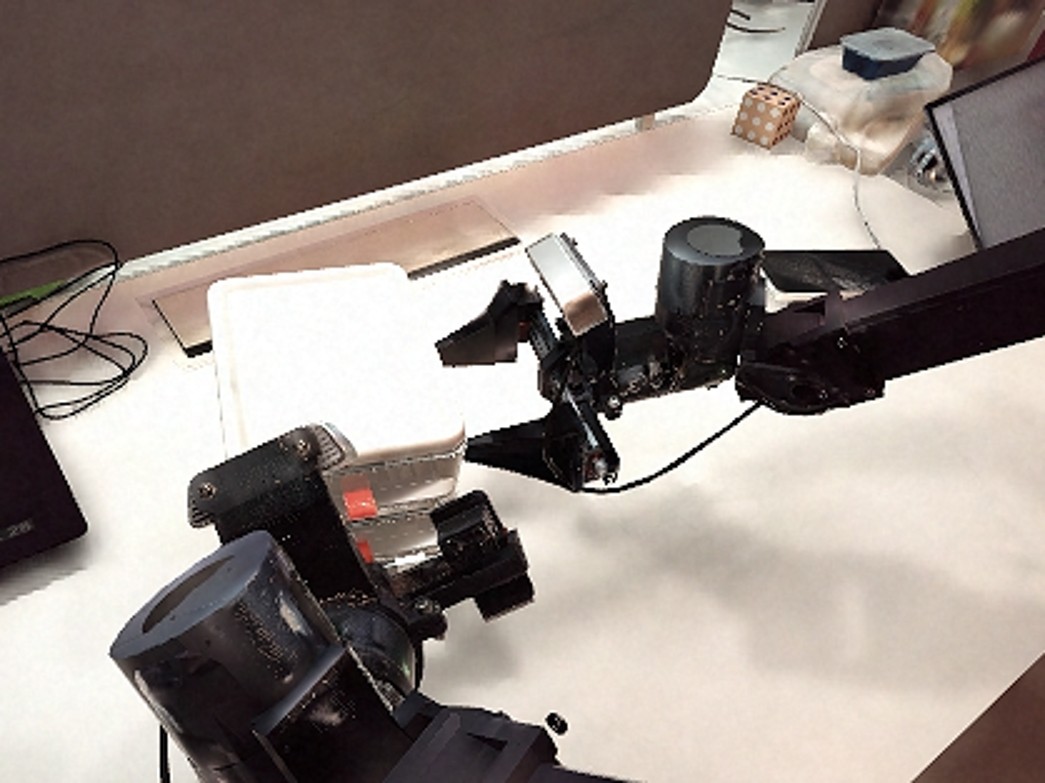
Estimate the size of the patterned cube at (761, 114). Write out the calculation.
Physical span: about 7.7 cm
Edges: (740, 107), (792, 126)
Apparent span = sqrt((792 - 740)^2 + (126 - 107)^2) = 55 px
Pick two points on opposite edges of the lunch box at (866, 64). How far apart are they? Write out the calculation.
Physical span: about 9.8 cm
Edges: (842, 62), (912, 69)
Apparent span = sqrt((912 - 842)^2 + (69 - 62)^2) = 70 px
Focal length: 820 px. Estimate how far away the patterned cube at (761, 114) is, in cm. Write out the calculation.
Distance = focal length * physical span / apparent span = 820 * 7.7 / 55 = 114.8 cm
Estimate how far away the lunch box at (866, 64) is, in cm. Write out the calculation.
Distance = focal length * physical span / apparent span = 820 * 9.8 / 70 = 114.8 cm
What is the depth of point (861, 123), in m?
1.06
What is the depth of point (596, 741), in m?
0.50
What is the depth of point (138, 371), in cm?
70.2
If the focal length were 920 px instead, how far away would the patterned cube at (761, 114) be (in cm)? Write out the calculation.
Distance = focal length * physical span / apparent span = 920 * 7.7 / 55 = 128.8 cm
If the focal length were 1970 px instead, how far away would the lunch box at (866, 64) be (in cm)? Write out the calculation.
Distance = focal length * physical span / apparent span = 1970 * 9.8 / 70 = 275.8 cm
